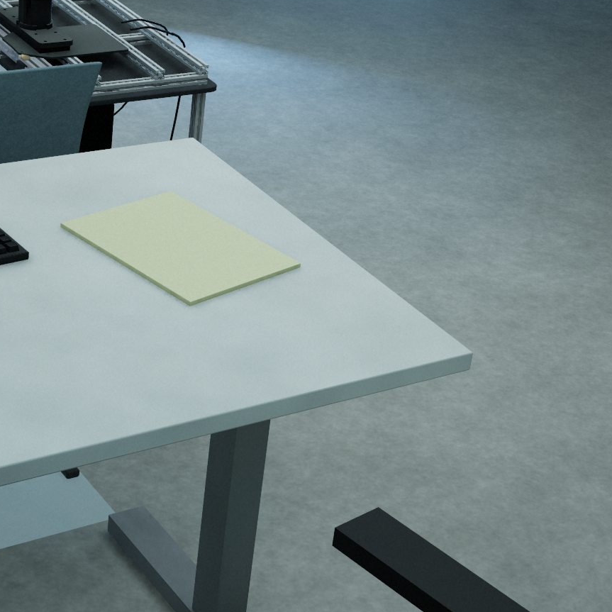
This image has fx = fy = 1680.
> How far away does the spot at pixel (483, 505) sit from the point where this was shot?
3.19 meters
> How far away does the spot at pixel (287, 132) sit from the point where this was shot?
4.71 meters
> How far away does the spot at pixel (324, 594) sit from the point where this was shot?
2.89 meters
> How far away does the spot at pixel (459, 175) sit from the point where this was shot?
4.58 meters
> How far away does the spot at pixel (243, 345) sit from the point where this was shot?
2.16 meters
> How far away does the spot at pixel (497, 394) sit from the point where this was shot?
3.56 meters
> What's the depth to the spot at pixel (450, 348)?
2.22 meters
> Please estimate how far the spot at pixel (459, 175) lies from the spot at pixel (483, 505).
1.58 meters
